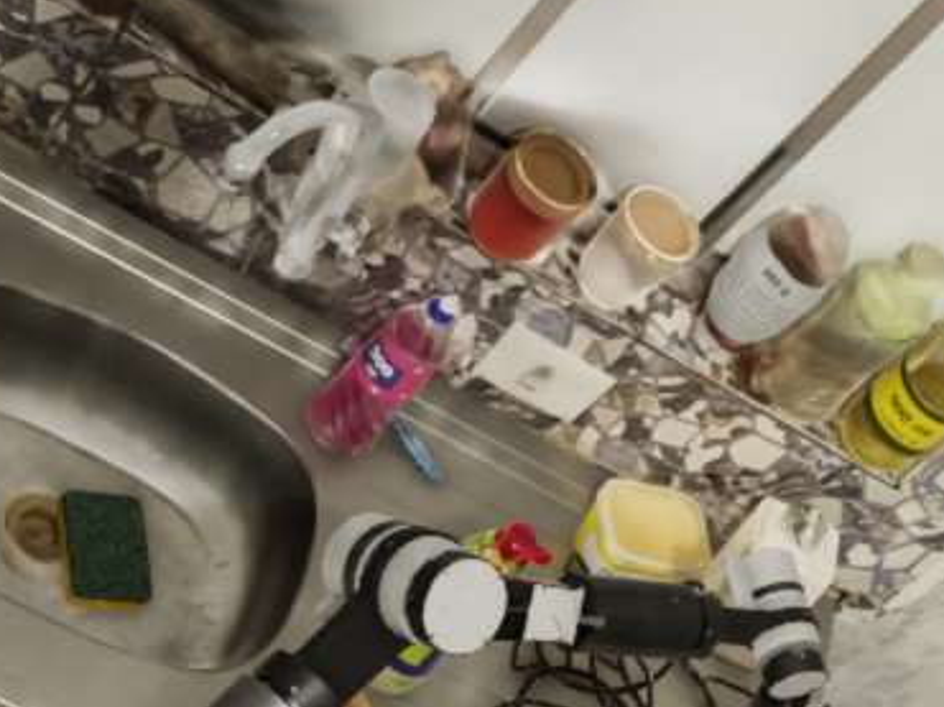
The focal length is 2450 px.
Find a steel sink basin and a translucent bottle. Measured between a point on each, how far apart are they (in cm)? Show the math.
Steel sink basin: pixel (215, 521), depth ≈ 230.2 cm
Translucent bottle: pixel (812, 348), depth ≈ 231.6 cm
Offset across the image ≈ 58.4 cm
Depth offset = 231.6 - 230.2 = 1.4 cm
Distance = √(offset across the image² + depth offset²) = √(58.4² + 1.4²) = 58.4 cm
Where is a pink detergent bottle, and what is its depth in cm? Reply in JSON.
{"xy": [394, 368], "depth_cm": 219.5}
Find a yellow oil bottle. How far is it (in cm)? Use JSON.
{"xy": [940, 373], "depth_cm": 228.2}
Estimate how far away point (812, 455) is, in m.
2.392
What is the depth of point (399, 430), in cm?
232.2
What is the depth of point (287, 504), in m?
2.265
